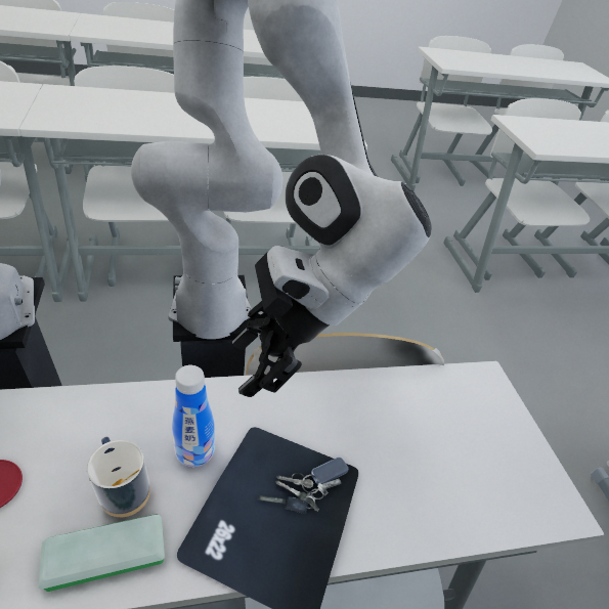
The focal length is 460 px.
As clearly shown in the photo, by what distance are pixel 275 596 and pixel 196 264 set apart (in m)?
0.576

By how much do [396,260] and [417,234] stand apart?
0.119 ft

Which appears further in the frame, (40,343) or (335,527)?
(40,343)

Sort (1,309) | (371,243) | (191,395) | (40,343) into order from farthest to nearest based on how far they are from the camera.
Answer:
1. (40,343)
2. (1,309)
3. (191,395)
4. (371,243)

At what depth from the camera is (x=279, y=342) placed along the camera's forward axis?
61.3 centimetres

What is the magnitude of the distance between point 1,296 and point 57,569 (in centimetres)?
53.1

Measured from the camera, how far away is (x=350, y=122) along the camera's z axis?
25.72 inches

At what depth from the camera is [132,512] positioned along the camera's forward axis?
0.689 meters

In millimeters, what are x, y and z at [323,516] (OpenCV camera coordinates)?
(32, 345, 726)

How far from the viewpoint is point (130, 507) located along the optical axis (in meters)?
0.676

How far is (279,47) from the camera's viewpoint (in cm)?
58.6

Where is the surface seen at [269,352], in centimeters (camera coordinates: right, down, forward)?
(-4.7, 6.5, 61.7)

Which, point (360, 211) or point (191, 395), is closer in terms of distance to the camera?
point (360, 211)

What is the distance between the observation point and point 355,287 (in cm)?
55.8

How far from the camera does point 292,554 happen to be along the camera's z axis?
0.678 metres

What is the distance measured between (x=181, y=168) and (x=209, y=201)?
0.067 metres

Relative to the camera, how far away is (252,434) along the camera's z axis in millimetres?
831
